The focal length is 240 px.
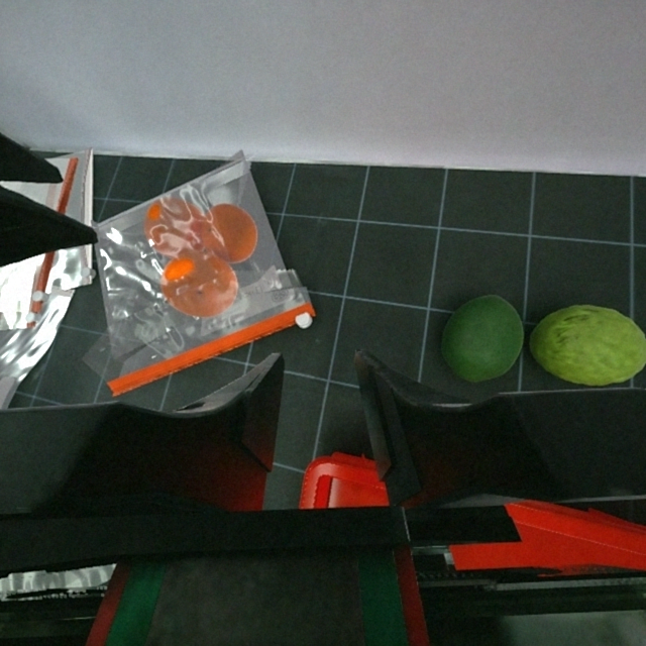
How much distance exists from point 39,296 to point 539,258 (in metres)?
0.692

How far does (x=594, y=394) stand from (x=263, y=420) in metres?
0.098

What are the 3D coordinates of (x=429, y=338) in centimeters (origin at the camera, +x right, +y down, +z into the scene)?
(12.9, 1.9, 28.9)

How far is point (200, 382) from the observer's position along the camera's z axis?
0.321 m

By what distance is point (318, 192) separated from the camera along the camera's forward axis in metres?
0.347

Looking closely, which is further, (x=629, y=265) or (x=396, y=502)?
(x=629, y=265)

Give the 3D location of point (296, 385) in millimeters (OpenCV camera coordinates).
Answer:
(-34, 78, 302)

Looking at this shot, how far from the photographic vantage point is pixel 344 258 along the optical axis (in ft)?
1.059

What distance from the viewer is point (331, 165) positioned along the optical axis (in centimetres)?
35.2

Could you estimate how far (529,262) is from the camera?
0.944 ft

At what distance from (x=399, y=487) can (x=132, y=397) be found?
1.258ft

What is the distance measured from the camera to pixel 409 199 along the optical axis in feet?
1.065

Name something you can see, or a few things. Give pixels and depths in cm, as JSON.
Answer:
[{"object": "clear bag", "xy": [153, 335], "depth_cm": 27.2}, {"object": "orange fruit", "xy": [180, 270], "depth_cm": 26.0}, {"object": "light green fruit", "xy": [595, 348], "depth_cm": 20.2}, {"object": "dark green fruit", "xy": [468, 339], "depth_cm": 22.6}]

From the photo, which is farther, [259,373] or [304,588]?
[259,373]

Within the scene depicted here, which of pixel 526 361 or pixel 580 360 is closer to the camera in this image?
pixel 580 360

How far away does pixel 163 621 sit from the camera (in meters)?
0.021

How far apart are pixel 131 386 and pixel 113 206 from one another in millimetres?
312

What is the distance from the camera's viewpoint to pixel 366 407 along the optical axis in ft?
0.402
